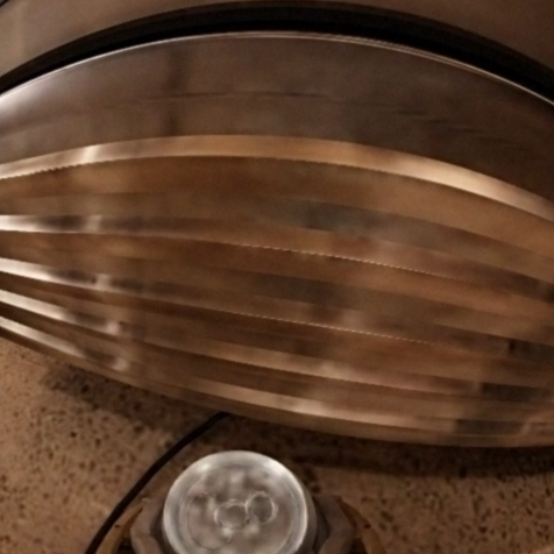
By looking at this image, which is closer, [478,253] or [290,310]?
[478,253]

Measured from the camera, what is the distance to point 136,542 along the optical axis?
73 mm

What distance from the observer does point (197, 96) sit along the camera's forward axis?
13.1cm

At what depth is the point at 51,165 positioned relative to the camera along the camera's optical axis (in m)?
0.156

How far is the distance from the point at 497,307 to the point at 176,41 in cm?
23.3

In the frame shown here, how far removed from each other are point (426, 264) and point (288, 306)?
8.8 cm

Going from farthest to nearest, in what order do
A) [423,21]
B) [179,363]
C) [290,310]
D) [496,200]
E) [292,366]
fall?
[179,363], [292,366], [290,310], [496,200], [423,21]

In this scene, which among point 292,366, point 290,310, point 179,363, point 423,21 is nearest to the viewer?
point 423,21

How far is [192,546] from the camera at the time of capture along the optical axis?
76mm

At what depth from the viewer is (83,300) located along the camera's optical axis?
0.775 ft

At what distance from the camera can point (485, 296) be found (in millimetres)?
157

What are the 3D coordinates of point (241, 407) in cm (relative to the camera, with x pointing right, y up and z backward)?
(-3.4, -12.8, -28.0)

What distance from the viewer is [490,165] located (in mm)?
124

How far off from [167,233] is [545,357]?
28.6cm

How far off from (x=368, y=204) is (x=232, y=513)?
15.1 cm

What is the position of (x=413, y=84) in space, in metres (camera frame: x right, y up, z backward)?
(0.061, 0.085, -0.109)

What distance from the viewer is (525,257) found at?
0.471ft

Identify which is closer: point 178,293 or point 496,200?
point 496,200

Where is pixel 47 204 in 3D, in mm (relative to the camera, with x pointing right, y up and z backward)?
(-172, 61, -183)

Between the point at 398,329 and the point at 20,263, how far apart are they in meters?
0.332

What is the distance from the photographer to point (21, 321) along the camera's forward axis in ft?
0.946

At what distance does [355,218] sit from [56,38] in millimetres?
207

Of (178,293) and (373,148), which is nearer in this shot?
(373,148)
